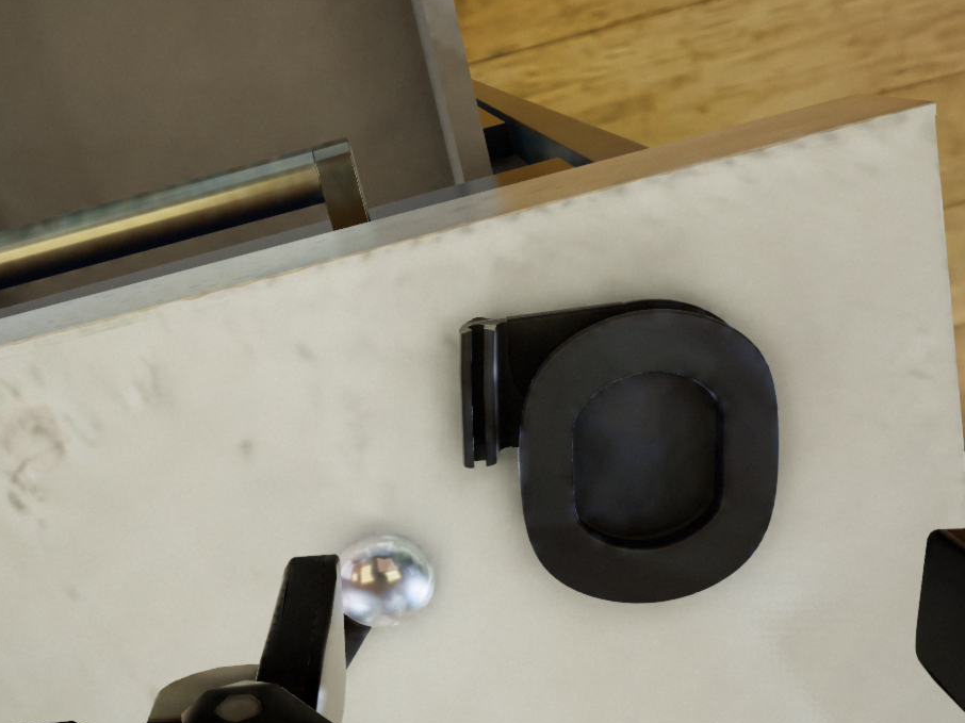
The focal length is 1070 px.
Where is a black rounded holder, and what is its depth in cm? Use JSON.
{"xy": [671, 476], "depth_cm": 22.2}
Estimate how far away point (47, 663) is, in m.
0.242
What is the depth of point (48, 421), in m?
0.223
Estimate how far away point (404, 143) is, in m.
0.515
